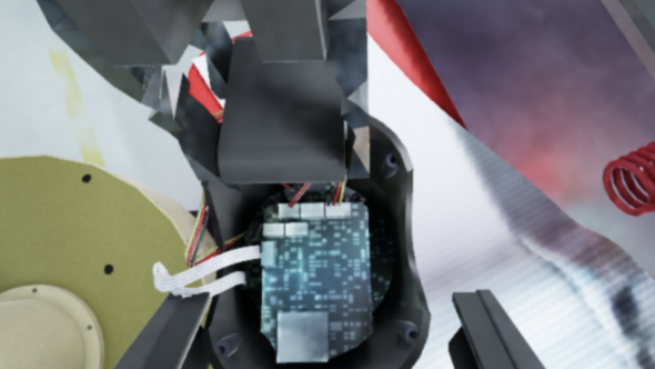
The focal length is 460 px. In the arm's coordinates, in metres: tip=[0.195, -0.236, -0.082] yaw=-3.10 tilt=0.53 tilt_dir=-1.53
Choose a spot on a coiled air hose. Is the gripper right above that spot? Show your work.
Coiled air hose: pixel (630, 163)
Going straight down, the gripper lands at: (331, 295)
Offset right in the image: about 0.289 m
Offset up in the image: about 0.104 m
Image right, in the arm's axes = (cos(yaw), sin(yaw)) = (cos(-3.10), sin(-3.10)) = (-0.999, -0.042)
Image up, in the arm's axes = (-sin(yaw), cos(yaw)) = (0.042, -0.999)
Move = offset right * image right + offset up * image up = 0.289 * (-0.999, -0.042) + 0.104 * (0.042, -0.999) = (-0.284, -0.116) m
Goal = tip + move = (0.195, -0.236) + (-0.284, -0.116) = (-0.089, -0.352) m
Length of the move = sqrt((-0.284)^2 + (-0.116)^2) = 0.307 m
Lined up (within 0.02 m)? 0.307 >= 0.02, so no
